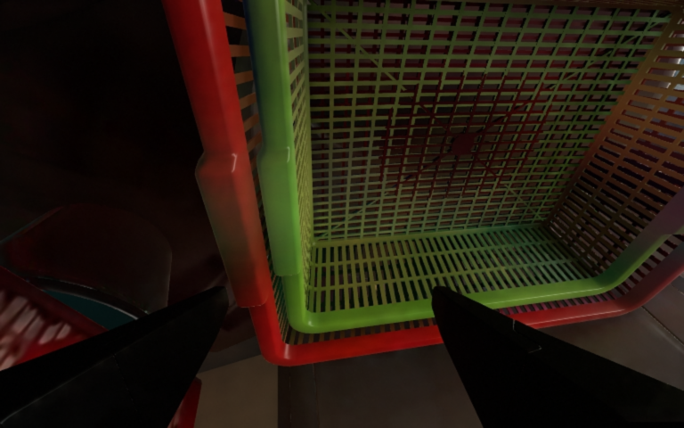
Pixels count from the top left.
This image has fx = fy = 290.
Query: Say which is more distant from the camera: the red plastic basket @ (x=207, y=20) or the green plastic basket @ (x=273, y=58).
Result: Probably the green plastic basket.
Query: Is the camera more than 20 inches away from the surface at (x=239, y=39)?
Result: no
Query: Is distance camera to the surface at (x=133, y=341) smaller than 5 inches?
Result: yes
